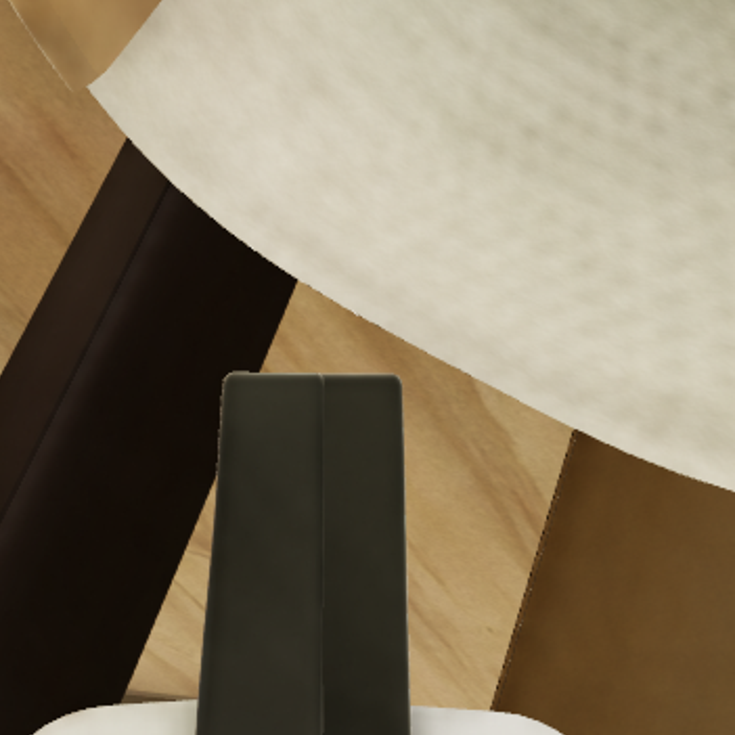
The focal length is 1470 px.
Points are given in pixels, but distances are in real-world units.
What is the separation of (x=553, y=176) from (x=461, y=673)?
110.3 cm

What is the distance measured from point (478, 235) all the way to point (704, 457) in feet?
0.23

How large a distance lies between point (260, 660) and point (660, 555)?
1.350ft

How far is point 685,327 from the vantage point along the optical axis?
339 millimetres

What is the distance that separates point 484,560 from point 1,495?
732 mm

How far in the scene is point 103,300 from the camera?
55.2 centimetres

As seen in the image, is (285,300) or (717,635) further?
(285,300)

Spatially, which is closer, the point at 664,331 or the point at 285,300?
the point at 664,331

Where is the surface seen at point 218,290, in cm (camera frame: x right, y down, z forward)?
(-6.0, -3.1, 59.5)

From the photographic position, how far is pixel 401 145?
0.33m

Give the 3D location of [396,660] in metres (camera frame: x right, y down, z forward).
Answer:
(0.002, 0.017, 0.086)

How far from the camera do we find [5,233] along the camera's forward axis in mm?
1030

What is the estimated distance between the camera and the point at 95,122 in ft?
2.94

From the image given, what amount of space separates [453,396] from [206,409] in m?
0.45

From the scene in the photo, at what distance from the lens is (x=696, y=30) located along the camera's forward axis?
14.88 inches

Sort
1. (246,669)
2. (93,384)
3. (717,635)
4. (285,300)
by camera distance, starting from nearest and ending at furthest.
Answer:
1. (246,669)
2. (717,635)
3. (93,384)
4. (285,300)

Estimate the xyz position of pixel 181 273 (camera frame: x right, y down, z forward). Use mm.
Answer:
(-73, -37, 579)

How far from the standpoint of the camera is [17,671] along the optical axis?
49.4cm

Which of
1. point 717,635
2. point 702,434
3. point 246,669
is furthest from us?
point 717,635

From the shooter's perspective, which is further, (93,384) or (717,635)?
(93,384)

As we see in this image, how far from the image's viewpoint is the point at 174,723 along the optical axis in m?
0.09

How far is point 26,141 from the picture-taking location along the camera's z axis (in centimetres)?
93.5

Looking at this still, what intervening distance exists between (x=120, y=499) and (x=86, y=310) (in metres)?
0.07
